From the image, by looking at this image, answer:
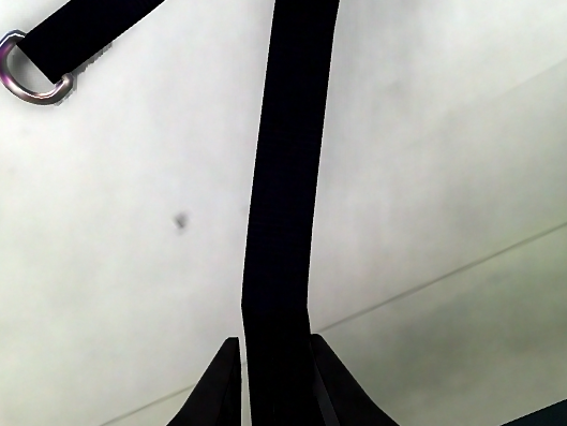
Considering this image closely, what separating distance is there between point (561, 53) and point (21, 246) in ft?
0.723

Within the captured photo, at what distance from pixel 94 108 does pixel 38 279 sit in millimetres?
80

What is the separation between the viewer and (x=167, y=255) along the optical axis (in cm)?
16.7

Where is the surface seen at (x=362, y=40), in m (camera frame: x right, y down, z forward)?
(0.028, -0.060, 0.139)

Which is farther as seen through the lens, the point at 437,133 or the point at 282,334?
the point at 437,133

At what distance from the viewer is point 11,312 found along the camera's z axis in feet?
0.576

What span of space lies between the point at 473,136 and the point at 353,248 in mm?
63

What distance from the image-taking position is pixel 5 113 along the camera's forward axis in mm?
144

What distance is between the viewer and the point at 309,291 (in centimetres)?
17.5

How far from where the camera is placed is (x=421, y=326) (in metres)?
0.183

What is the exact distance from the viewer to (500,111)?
14.9 cm

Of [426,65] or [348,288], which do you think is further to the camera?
[348,288]

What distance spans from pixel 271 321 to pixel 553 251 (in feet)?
0.449

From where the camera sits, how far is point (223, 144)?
0.151 m

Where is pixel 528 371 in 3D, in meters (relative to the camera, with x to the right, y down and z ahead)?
(0.117, 0.076, 0.194)

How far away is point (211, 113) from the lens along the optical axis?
14.6 cm

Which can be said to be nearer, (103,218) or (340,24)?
(340,24)
